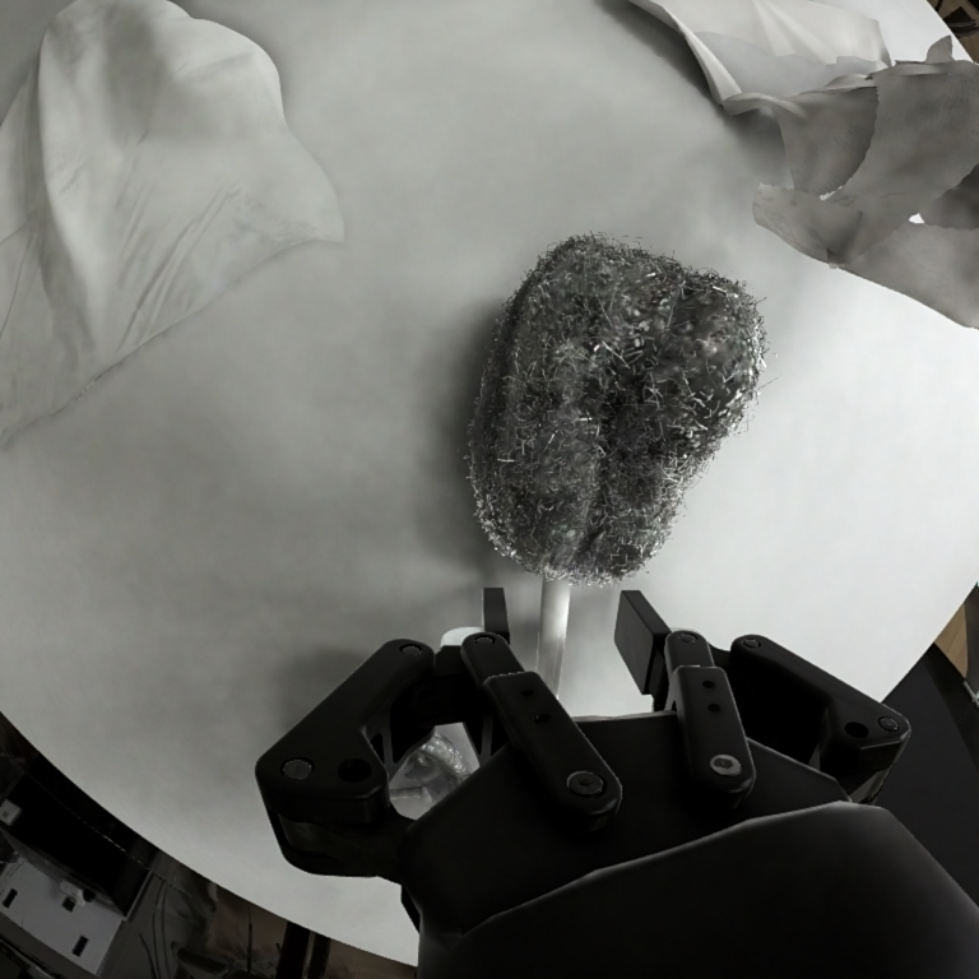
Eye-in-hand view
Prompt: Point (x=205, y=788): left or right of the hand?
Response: left

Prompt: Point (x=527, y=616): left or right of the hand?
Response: left

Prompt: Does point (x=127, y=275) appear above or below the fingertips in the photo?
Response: above

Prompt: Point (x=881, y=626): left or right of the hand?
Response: right

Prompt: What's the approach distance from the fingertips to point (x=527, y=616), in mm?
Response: 9 millimetres

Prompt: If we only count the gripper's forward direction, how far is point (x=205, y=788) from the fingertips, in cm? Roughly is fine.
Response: 2 centimetres

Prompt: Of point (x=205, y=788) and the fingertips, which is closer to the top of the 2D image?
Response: the fingertips

